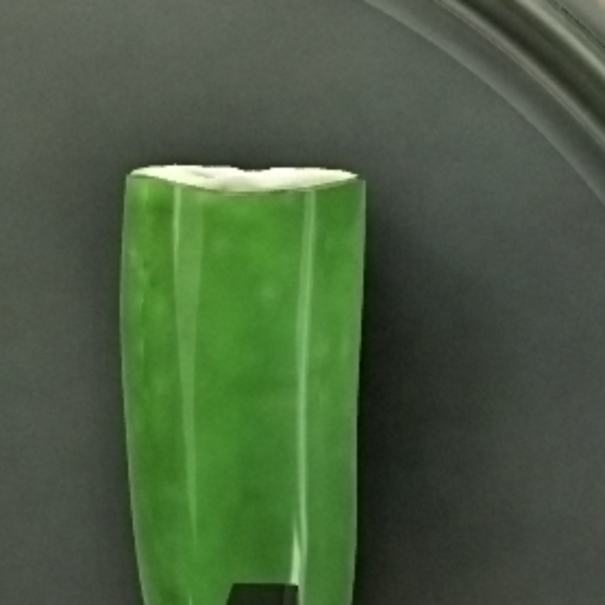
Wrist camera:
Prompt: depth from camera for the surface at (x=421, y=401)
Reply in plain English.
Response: Depth: 26.2 centimeters.

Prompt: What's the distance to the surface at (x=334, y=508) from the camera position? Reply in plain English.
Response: The depth is 23.2 centimeters.

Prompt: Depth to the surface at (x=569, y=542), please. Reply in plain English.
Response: Approximately 26.3 centimeters.

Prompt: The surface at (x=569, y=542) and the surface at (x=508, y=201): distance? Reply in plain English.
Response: roughly 6.7 centimeters

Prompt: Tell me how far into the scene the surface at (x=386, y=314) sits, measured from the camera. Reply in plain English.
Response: That's 26.1 centimeters.

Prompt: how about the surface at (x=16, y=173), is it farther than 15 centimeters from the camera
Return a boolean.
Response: true

